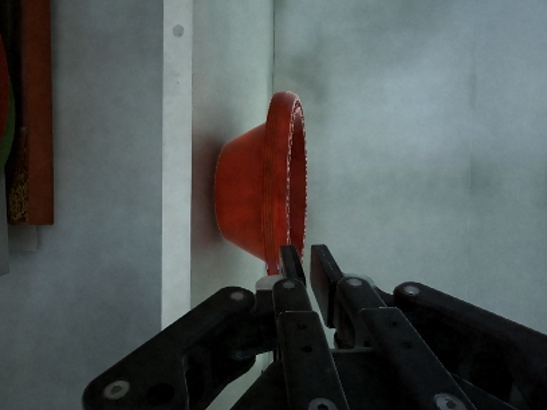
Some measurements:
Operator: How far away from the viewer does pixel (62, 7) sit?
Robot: 0.559 m
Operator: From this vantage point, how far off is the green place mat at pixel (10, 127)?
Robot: 0.518 m
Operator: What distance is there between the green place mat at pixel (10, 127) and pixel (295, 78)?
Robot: 0.421 m
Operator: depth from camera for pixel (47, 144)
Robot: 0.559 m
